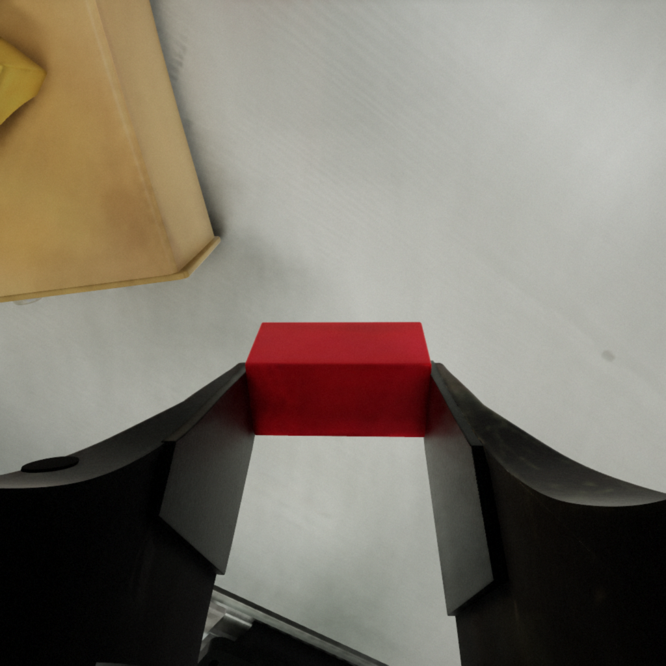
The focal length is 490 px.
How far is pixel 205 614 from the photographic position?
116 millimetres

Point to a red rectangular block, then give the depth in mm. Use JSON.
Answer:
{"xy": [313, 376], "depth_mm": 132}

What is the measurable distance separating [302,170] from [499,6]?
4.37 inches

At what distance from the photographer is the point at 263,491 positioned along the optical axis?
12.96 inches

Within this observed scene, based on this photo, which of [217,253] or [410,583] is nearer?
[217,253]

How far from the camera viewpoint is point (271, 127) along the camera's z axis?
234mm

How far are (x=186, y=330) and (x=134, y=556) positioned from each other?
0.695 ft

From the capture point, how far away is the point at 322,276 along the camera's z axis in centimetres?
26.5

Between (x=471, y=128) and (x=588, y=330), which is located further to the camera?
(x=588, y=330)

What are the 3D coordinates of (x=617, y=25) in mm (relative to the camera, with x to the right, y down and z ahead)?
(124, -134, 213)

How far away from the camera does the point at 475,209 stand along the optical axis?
248 mm

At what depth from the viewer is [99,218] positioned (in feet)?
0.617

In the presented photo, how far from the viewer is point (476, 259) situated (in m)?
0.259

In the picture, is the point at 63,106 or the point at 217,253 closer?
the point at 63,106

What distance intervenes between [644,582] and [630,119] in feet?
0.826

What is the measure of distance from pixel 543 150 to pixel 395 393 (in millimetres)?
169

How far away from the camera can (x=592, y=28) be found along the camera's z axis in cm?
21.4

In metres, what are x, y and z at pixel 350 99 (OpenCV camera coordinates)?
(0.008, -0.109, 0.228)
